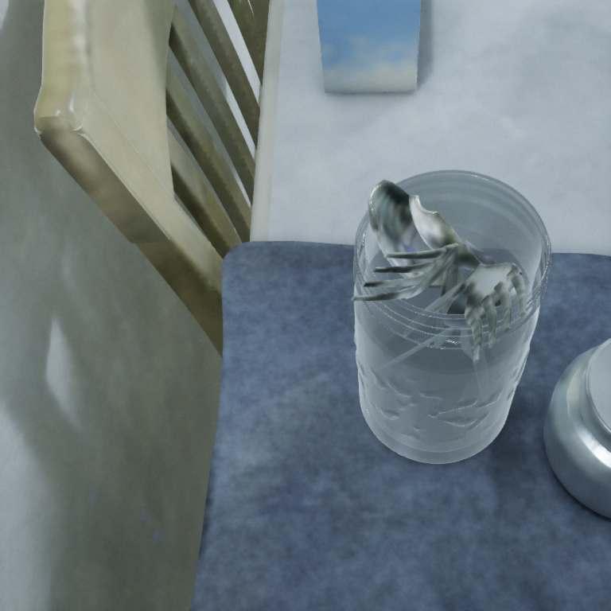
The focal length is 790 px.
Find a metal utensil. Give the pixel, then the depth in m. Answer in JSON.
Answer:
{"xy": [471, 258], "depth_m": 0.281}

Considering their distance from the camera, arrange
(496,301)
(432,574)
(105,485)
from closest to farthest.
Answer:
(496,301) < (432,574) < (105,485)

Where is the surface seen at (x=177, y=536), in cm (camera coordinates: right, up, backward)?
(-13.0, -23.4, -79.7)

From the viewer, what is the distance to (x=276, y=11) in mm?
599

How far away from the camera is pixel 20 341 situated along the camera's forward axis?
0.45m

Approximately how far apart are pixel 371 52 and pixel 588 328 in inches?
8.92

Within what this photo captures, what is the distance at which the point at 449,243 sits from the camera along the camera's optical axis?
275 millimetres

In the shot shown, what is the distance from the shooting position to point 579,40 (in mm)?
553

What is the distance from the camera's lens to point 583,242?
46.0 centimetres

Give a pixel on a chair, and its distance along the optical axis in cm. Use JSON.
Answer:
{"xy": [103, 118], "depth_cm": 37.7}

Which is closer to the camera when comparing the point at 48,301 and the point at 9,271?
the point at 9,271

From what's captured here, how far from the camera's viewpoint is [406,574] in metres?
0.36

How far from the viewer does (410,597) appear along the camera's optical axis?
13.99 inches

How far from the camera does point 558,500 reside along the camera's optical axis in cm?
37.2

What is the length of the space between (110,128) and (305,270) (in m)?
0.14

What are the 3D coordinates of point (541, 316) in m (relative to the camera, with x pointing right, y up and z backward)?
(0.128, -0.006, -0.427)

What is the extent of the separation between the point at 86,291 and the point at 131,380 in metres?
0.12

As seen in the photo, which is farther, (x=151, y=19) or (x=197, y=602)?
(x=151, y=19)

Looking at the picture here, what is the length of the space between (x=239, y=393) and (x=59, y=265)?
0.17 m
